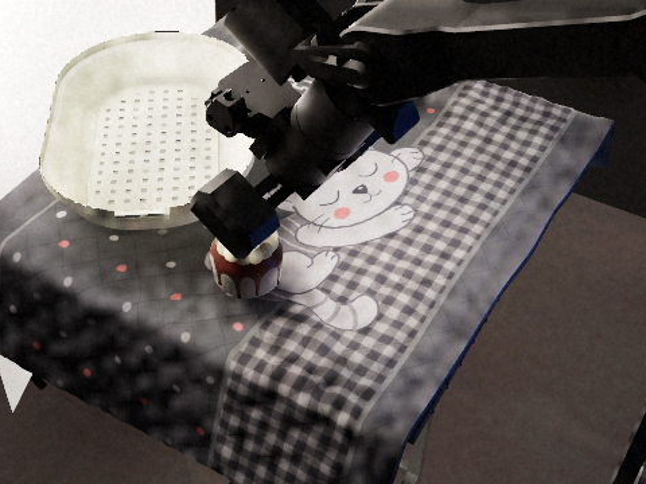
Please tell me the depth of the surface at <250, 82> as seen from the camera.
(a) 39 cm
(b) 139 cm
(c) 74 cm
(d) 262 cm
c
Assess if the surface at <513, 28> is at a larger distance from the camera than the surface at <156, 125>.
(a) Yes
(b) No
b
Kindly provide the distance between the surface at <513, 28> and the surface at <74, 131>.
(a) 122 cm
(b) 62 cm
b
